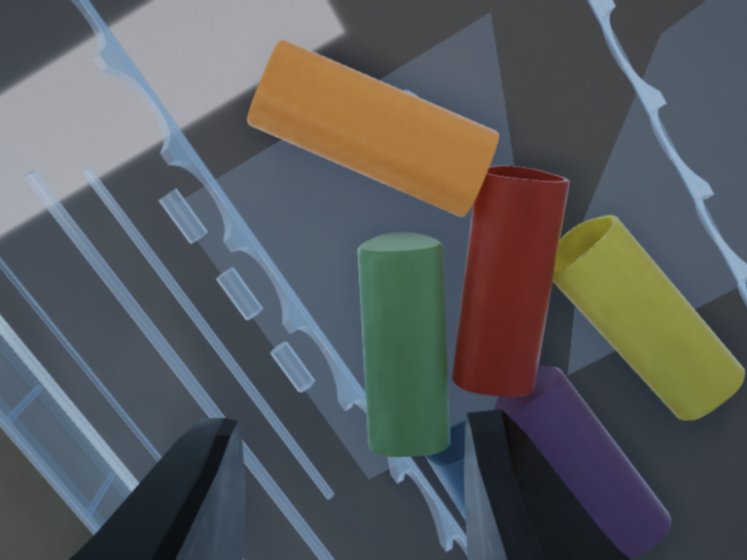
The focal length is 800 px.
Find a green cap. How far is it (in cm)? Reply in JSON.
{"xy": [422, 391], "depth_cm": 11.8}
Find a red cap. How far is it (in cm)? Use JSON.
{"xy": [513, 219], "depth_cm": 10.9}
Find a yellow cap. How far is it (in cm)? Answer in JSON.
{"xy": [674, 341], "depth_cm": 11.6}
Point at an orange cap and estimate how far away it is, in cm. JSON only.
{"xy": [314, 105], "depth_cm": 10.4}
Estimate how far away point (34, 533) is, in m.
0.140
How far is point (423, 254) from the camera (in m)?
0.112
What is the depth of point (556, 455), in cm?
12.1
